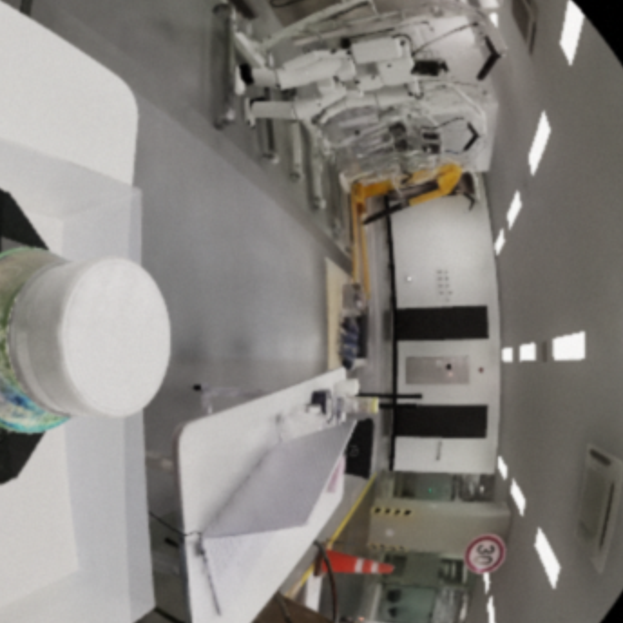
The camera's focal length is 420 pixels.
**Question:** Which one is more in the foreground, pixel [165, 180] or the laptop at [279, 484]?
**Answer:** laptop at [279, 484]

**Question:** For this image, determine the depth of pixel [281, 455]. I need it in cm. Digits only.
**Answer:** 89.0

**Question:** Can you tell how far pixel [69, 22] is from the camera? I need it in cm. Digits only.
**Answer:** 113.7

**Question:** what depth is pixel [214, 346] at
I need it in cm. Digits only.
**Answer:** 204.8

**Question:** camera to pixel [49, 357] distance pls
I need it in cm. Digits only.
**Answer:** 7.3

